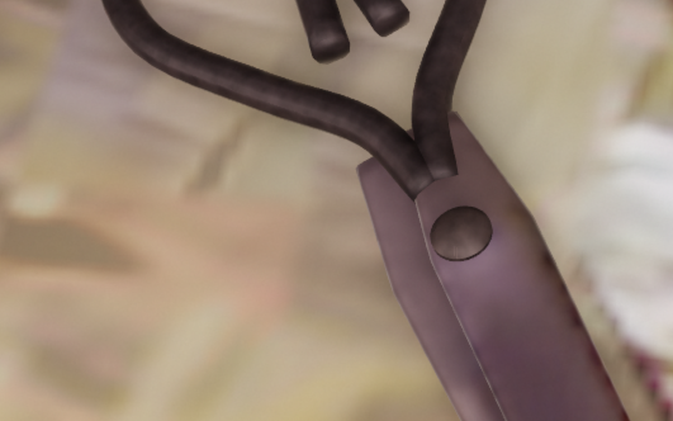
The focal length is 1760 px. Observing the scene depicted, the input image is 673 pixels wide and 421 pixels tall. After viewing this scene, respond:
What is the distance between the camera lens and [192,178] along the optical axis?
262 millimetres

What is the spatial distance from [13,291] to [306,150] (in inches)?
1.89

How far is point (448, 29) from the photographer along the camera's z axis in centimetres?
25.6

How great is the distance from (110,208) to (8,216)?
0.68 inches

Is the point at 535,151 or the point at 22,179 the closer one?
the point at 535,151

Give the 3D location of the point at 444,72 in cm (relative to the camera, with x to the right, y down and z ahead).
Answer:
(1.5, -2.0, 25.3)

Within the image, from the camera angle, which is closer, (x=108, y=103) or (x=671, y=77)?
(x=671, y=77)

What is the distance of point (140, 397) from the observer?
242mm

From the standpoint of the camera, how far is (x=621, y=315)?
0.231 metres

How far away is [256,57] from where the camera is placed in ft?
0.890

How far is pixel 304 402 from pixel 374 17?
0.062m

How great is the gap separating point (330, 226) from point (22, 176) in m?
0.053

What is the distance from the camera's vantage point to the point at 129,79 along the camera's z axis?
27.7 cm

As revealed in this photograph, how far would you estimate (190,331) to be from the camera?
0.246 meters

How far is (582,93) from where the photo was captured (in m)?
0.249

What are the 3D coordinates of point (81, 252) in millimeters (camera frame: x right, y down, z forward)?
(-38, 6, 260)
